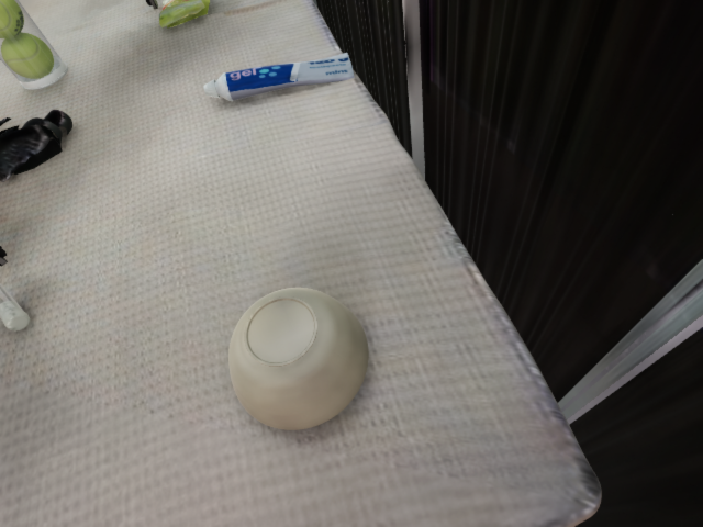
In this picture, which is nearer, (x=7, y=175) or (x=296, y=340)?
(x=296, y=340)

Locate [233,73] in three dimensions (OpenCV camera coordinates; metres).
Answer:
(-0.155, -0.250, 0.547)

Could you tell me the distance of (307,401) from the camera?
0.301 meters

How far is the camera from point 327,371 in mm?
302

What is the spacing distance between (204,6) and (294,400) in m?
0.715

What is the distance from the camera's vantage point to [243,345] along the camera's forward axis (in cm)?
30.9

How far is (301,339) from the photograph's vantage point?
303 mm

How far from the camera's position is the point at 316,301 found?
1.061 ft

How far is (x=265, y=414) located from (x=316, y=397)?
0.145 feet

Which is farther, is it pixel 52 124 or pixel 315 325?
pixel 52 124

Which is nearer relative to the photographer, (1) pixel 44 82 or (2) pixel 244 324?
(2) pixel 244 324

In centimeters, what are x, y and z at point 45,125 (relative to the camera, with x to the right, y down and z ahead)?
(-40.3, -18.1, 54.9)

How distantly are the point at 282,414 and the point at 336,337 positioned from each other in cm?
6.9

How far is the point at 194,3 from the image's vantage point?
705 millimetres

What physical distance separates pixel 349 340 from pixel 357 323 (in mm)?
32

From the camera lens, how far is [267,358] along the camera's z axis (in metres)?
0.298

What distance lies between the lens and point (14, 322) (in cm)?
40.1
